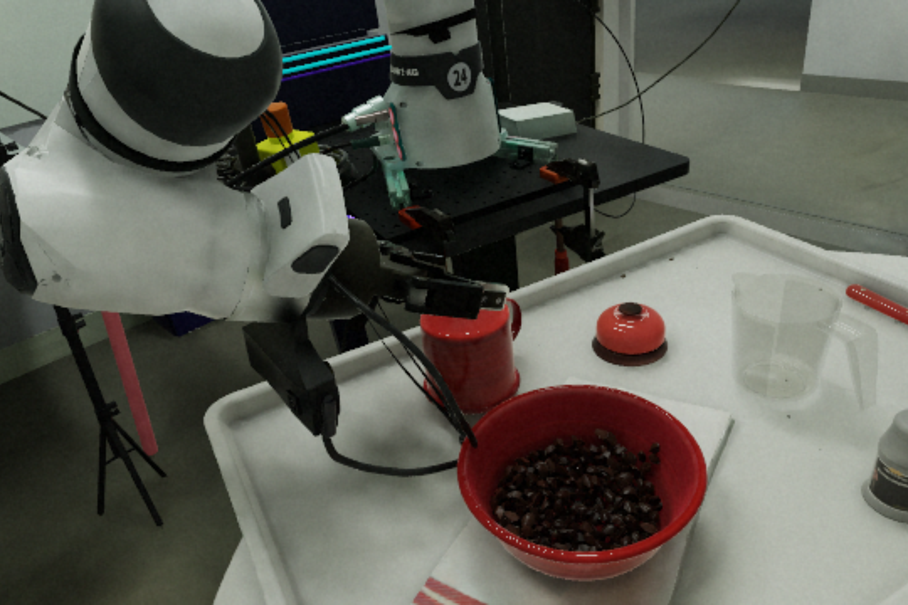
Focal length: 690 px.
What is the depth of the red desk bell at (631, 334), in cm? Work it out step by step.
True span ≈ 6.4 cm
Edge pixels: (595, 334), (665, 334)
Span in the image = 665 - 595 = 70 px
Depth = focal length · true span / span in the image = 690 · 6.4 / 70 = 63.1 cm
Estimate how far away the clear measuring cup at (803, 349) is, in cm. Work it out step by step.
True span ≈ 10.2 cm
Edge pixels: (801, 399), (806, 277)
Span in the image = √((806 - 801)² + (399 - 277)²) = 122 px
Depth = focal length · true span / span in the image = 690 · 10.2 / 122 = 57.7 cm
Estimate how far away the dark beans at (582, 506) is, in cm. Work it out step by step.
True span ≈ 3.2 cm
Edge pixels: (555, 501), (601, 510)
Span in the image = √((601 - 555)² + (510 - 501)²) = 47 px
Depth = focal length · true span / span in the image = 690 · 3.2 / 47 = 47.0 cm
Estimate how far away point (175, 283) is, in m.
0.408
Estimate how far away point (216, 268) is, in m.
0.421
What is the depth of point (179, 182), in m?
0.429
